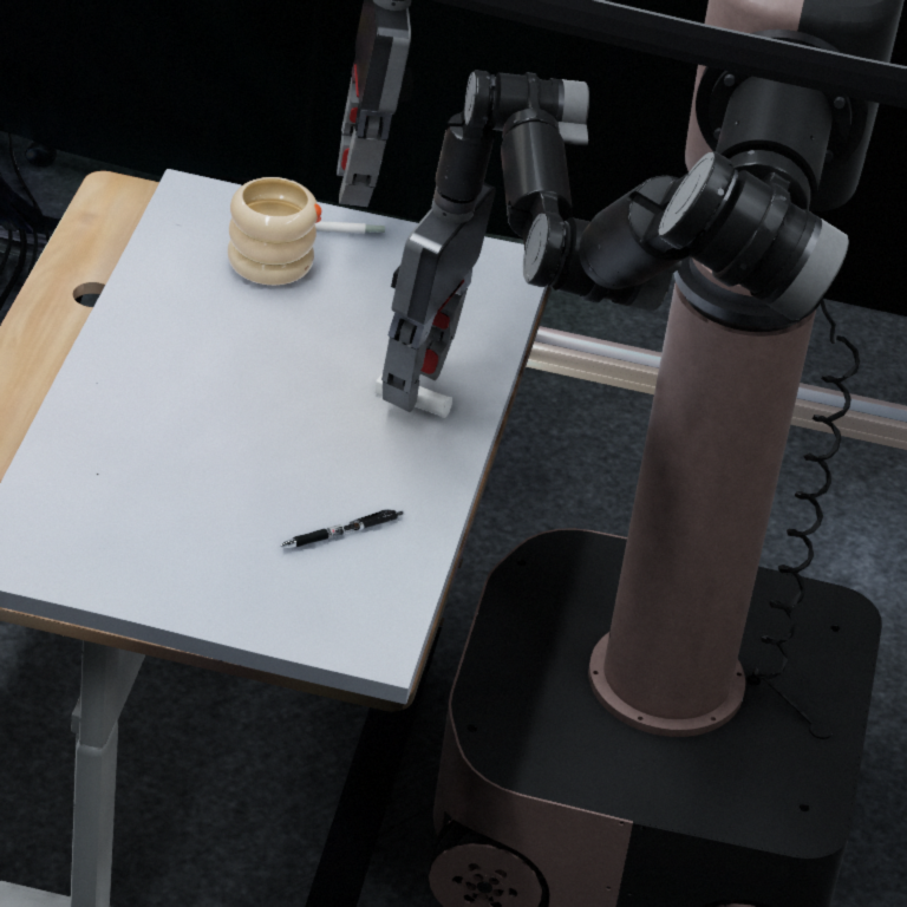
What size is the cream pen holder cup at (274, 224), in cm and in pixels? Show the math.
Physical size ≈ 12.9 cm
Opposite edges: (271, 284), (278, 177)
Size in the image = √((278 - 271)² + (284 - 177)²) = 107 px
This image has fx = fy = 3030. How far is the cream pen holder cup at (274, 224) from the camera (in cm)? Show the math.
Depth = focal length × physical size / size in the image = 3030 × 12.9 / 107 = 365.3 cm
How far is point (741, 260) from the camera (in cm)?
273.9
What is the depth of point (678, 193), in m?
2.802
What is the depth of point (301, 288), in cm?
360.3
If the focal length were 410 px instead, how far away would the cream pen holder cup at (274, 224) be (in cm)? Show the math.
Depth = focal length × physical size / size in the image = 410 × 12.9 / 107 = 49.4 cm
